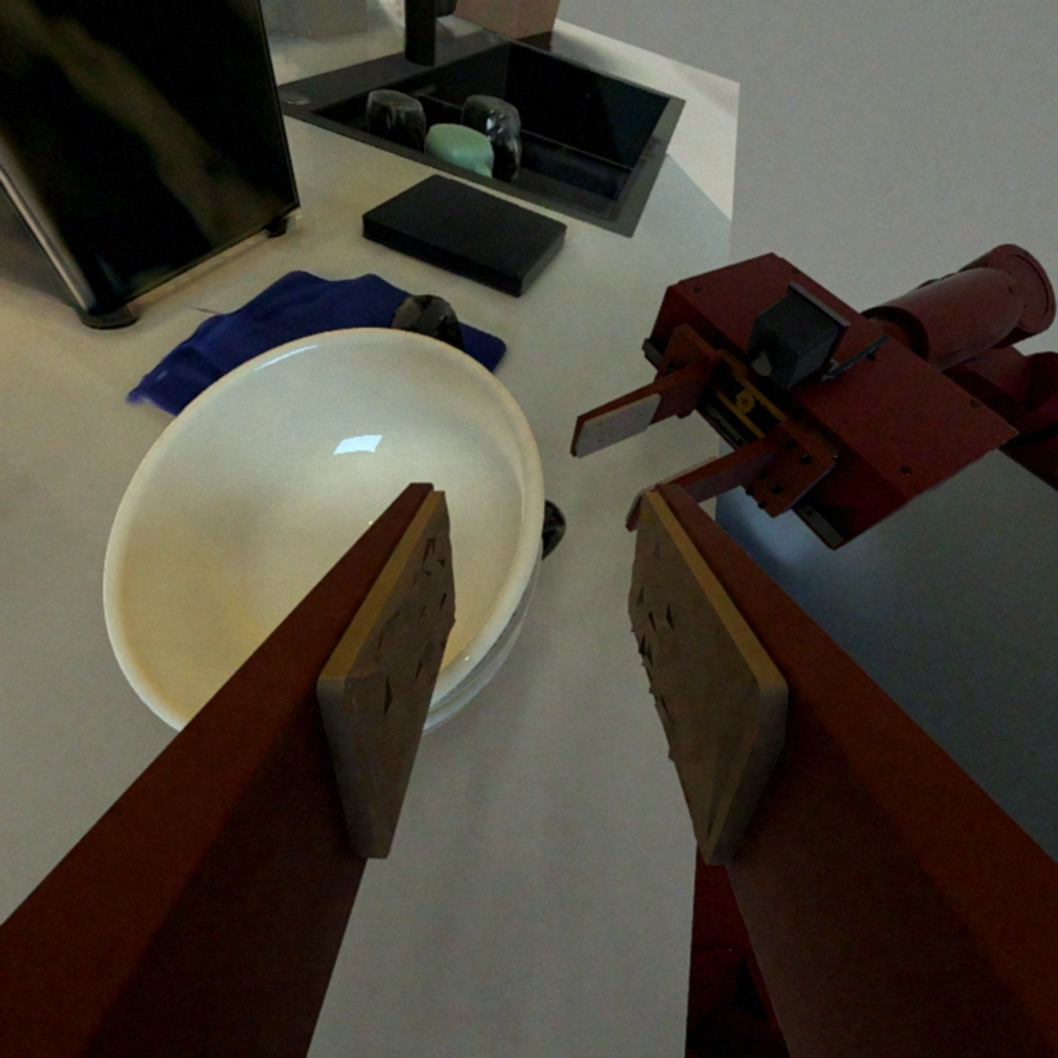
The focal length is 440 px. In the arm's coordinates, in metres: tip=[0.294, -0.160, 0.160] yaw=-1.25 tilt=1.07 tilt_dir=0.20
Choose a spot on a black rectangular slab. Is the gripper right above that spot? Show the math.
Black rectangular slab: at (477, 226)
Where the gripper would land: (491, 672)
Gap right in the image: about -0.029 m
Gap up in the image: about 0.385 m
Image right, in the arm's axes = (cos(yaw), sin(yaw)) = (cos(-1.25), sin(-1.25)) = (0.315, -0.949)
Image up, in the arm's axes = (-sin(yaw), cos(yaw)) = (0.949, 0.315)
Move = gap right * image right + gap up * image up = -0.029 * (0.315, -0.949) + 0.385 * (0.949, 0.315) = (0.356, 0.149) m
Target = tip + move = (0.294, -0.160) + (0.356, 0.149) = (0.650, -0.011) m
Length of the move = sqrt(0.356^2 + 0.149^2) = 0.386 m
Lined up (within 0.02 m)? 0.386 >= 0.02, so no
